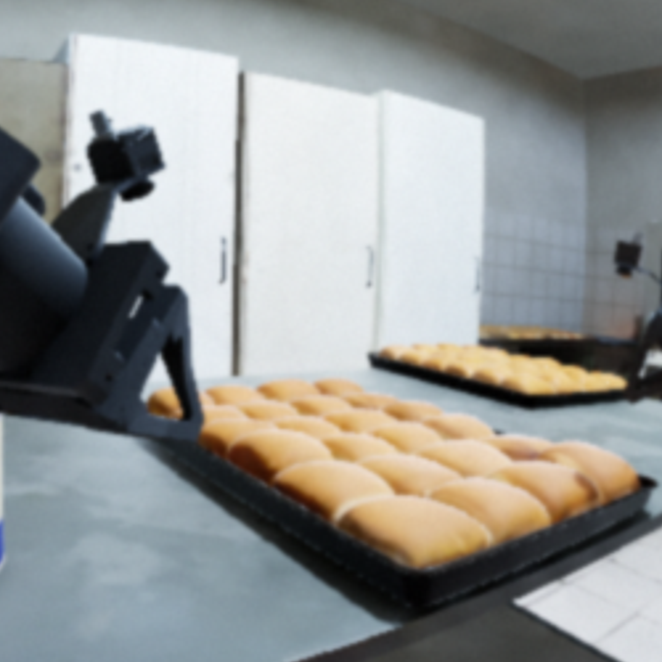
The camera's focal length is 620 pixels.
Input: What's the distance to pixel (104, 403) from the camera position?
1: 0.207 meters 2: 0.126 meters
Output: 1: 0.207 meters
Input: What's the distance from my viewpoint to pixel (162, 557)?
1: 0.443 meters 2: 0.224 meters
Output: 1: 0.443 meters
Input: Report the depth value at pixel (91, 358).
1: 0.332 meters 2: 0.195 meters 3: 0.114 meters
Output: 2: 0.195 meters
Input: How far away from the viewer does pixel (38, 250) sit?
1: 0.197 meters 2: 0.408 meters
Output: 1: 0.197 meters
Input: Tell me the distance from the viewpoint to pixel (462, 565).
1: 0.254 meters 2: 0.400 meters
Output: 2: 0.400 meters
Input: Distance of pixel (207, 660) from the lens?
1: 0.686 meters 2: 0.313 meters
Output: 2: 0.313 meters
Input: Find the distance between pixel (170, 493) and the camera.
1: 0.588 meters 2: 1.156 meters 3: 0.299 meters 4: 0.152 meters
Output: 1: 0.588 meters
